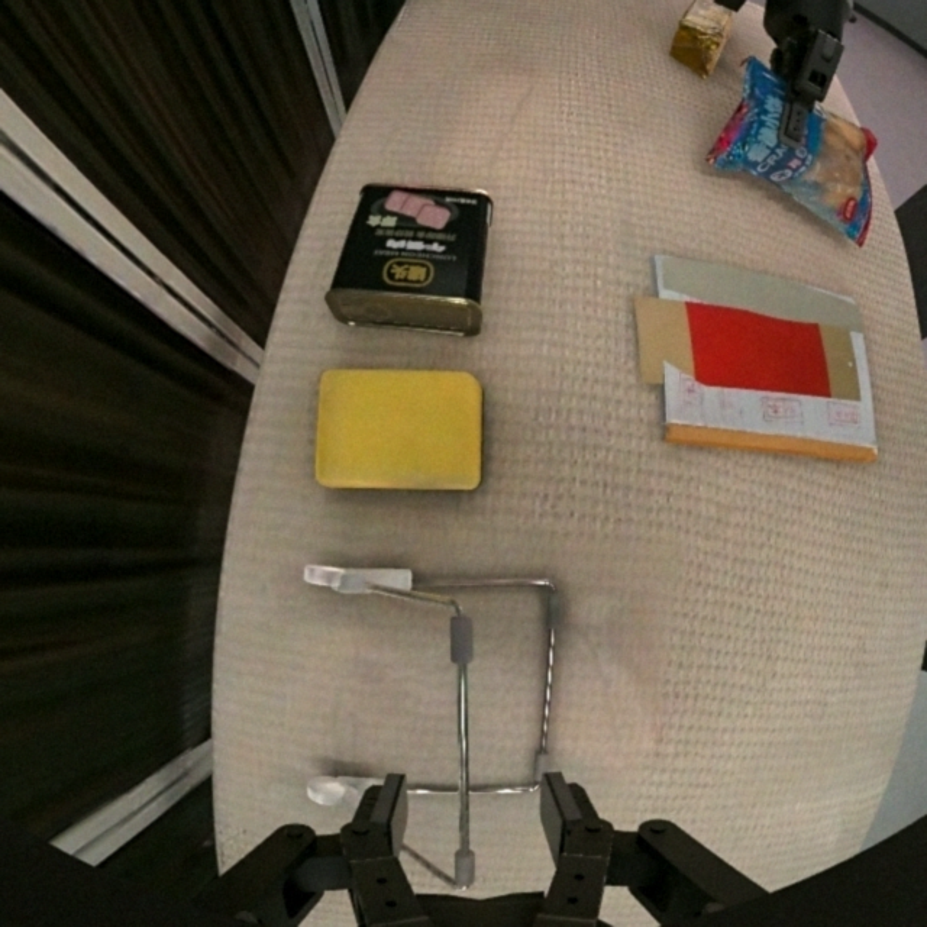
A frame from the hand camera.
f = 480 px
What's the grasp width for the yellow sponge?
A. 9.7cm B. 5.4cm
A. 9.7cm
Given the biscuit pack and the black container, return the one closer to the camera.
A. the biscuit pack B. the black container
B. the black container
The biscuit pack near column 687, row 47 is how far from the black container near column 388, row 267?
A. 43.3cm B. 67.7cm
A. 43.3cm
